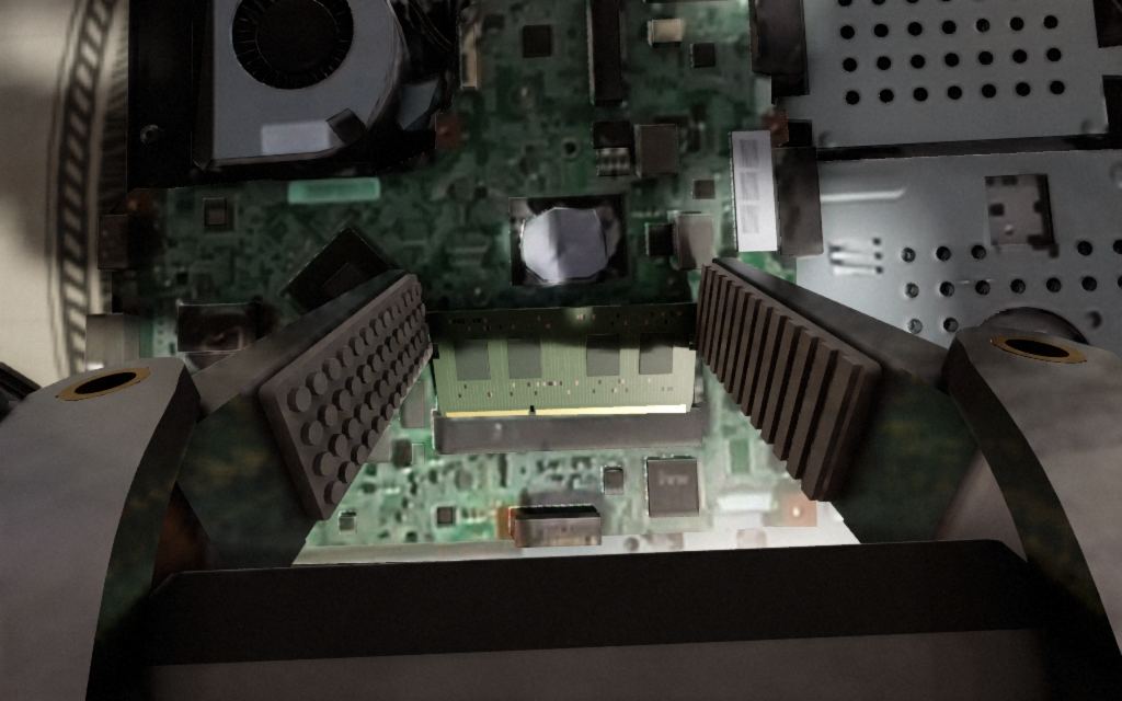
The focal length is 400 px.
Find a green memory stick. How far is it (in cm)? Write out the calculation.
Pixel: (506, 366)
Edge pixels: (434, 366), (695, 357)
Size in pixels = sqrt((695 - 434)**2 + (366 - 357)**2) = 261 px
Actual size ~ 6.7 cm
Distance from the camera = focal length * actual size / size in pixels = 400 * 6.7 / 261 = 10.3 cm
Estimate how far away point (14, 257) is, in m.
0.135
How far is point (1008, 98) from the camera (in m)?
0.120
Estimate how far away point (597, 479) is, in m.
0.108
